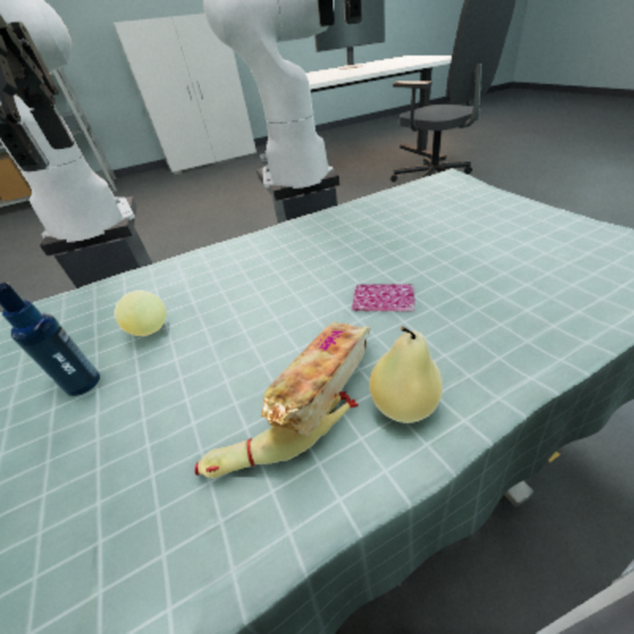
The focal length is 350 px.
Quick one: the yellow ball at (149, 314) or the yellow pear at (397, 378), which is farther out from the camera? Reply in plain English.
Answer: When the yellow pear at (397, 378) and the yellow ball at (149, 314) are compared by camera distance, the farther is the yellow ball.
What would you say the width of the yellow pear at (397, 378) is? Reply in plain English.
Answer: The physical width of the yellow pear at (397, 378) comes out to 6.7cm.
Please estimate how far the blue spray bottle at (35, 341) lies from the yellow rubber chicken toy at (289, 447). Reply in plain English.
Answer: Between the blue spray bottle at (35, 341) and the yellow rubber chicken toy at (289, 447), the distance is 28.9cm.
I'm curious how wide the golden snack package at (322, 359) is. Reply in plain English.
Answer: The golden snack package at (322, 359) has a width of 5.6cm.
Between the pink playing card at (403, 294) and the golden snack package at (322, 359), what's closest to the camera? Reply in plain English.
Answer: Comparing the pink playing card at (403, 294) with the golden snack package at (322, 359), the nearer to the camera is the golden snack package.
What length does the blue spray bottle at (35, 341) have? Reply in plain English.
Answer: Along its longest axis, the blue spray bottle at (35, 341) measures 12.0cm.
